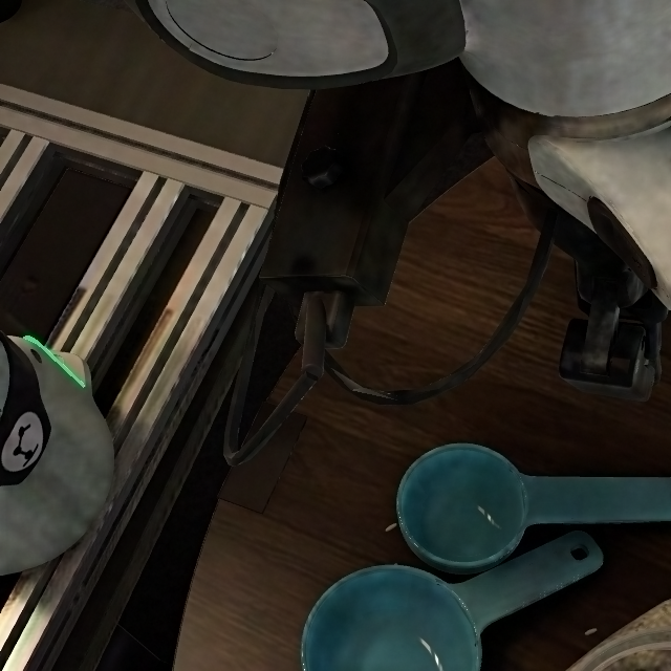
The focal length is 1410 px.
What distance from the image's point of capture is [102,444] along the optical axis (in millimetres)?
966

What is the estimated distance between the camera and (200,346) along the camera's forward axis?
1.009 m

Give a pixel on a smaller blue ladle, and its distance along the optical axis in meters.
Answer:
[471, 494], 0.692 meters

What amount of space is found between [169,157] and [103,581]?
33.0 centimetres

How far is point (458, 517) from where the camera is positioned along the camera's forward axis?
68.9 cm

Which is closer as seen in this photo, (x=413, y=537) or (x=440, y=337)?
(x=413, y=537)

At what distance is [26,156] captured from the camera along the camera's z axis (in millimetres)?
1104

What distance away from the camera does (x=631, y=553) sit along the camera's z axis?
2.198 ft

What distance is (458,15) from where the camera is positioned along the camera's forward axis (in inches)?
14.70

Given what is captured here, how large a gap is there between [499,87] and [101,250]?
2.234 ft

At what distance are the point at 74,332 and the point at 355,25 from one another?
0.700 metres

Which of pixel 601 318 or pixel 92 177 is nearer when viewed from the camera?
pixel 601 318

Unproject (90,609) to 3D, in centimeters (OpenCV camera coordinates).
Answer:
(-16.8, 18.8, 96.8)

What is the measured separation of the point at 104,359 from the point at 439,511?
1.365 feet

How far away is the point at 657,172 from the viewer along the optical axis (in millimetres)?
407

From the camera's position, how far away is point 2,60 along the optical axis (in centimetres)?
120.1

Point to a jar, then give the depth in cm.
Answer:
(650, 643), 51.6 cm

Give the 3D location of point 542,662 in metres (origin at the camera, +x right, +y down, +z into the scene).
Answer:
(0.096, 0.151, 0.654)
